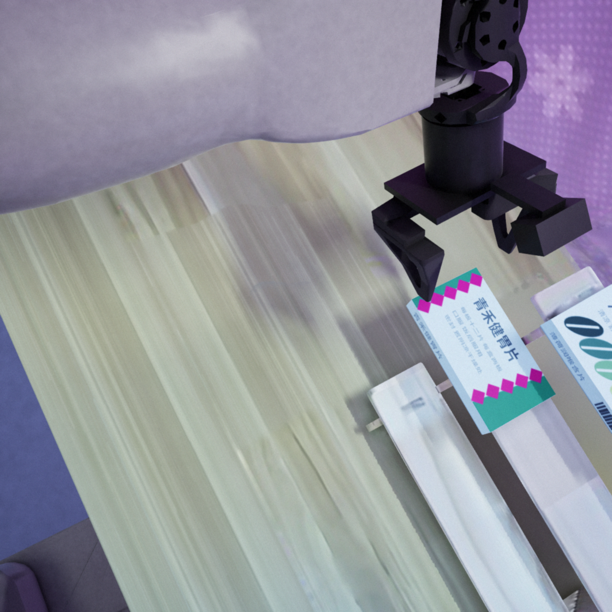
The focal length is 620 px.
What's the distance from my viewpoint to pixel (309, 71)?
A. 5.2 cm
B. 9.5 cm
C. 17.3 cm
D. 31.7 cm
D
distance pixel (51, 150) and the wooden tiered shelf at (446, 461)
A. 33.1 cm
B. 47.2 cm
B
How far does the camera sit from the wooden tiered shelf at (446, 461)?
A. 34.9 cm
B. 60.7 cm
B
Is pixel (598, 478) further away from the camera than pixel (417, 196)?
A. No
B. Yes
B
